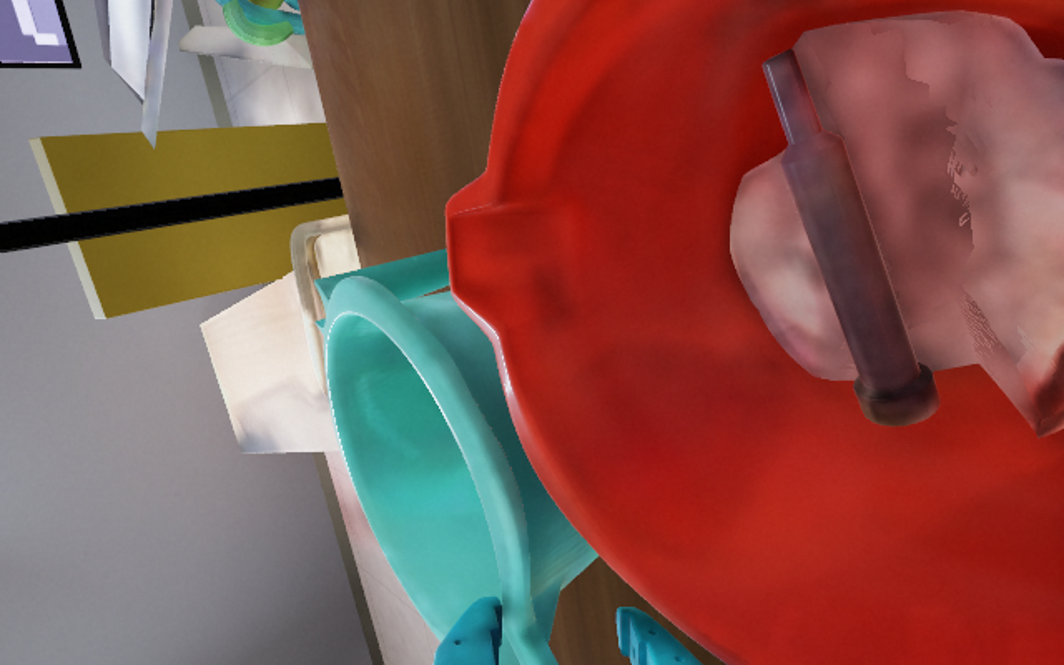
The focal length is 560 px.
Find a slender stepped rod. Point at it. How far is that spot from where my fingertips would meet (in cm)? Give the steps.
Where the fingertips would meet: at (552, 613), depth ≈ 14.2 cm
Slender stepped rod: at (837, 195), depth ≈ 11.2 cm
Ahead = object depth - fingertip depth = 11.2 - 14.2 = -3.0 cm
Right of the fingertips ≈ 5.6 cm
Down from the fingertips ≈ -9.9 cm
Total distance = √(ahead² + right² + down²) = √((-3.0)² + 5.6² + (-9.9)²) = 11.8 cm
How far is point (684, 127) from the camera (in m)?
0.133
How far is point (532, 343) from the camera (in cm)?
12.6
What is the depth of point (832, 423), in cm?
15.1
